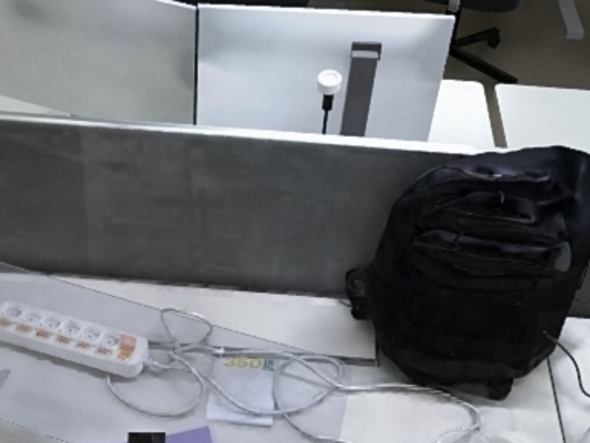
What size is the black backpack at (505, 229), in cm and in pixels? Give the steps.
Physical span ≈ 51.9 cm
Opposite edges: (406, 376), (563, 145)
Span in the image = √((563 − 406)² + (376 − 145)²) = 279 px
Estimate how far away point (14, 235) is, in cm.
195.1
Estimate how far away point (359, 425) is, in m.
1.772
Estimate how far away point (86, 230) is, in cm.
192.8
